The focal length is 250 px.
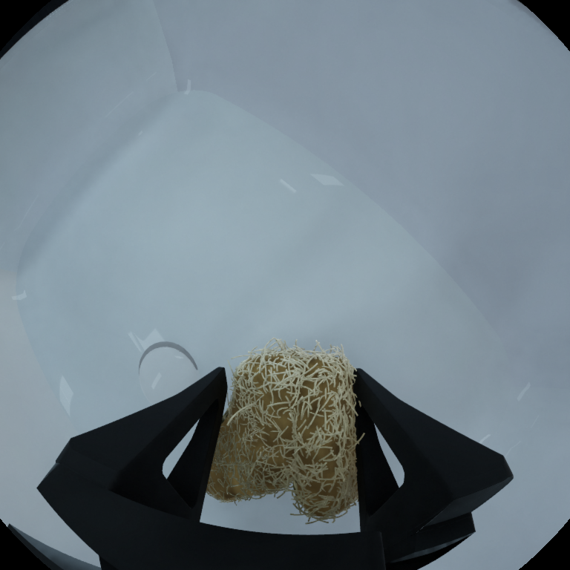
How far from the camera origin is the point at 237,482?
82 mm

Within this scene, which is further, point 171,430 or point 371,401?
point 371,401

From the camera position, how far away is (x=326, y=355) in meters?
0.094

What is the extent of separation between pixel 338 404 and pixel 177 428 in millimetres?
56

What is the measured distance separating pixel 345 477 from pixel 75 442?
0.088 meters

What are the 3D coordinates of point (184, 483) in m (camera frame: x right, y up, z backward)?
(-0.038, -0.076, -0.071)

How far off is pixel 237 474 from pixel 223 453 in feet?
0.048

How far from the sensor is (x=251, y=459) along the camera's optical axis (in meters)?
0.083

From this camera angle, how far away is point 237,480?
3.21 inches

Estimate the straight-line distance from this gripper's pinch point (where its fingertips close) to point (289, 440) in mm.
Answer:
33

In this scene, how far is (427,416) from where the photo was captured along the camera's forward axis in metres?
0.057

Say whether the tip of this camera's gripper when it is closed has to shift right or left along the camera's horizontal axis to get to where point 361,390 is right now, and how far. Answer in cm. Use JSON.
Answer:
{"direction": "right", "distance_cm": 2.8}

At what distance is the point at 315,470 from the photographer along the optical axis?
0.228 feet

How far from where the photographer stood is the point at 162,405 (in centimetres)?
6.5

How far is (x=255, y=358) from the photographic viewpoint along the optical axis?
9.5 centimetres

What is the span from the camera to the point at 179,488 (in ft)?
0.225

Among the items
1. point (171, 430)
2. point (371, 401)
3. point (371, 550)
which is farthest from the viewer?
point (371, 401)

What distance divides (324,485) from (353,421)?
0.030 metres

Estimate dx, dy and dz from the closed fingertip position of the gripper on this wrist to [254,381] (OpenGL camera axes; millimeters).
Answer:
(-13, 7, 21)

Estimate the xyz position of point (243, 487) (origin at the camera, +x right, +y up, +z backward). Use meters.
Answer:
(-0.017, -0.081, -0.079)

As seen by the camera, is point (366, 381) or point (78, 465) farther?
point (366, 381)

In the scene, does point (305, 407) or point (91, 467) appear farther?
point (305, 407)

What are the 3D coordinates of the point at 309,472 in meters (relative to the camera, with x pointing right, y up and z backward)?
(0.008, -0.062, -0.068)

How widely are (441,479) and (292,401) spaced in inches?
2.19

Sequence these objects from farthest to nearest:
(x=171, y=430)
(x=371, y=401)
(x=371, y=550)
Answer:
1. (x=371, y=401)
2. (x=171, y=430)
3. (x=371, y=550)
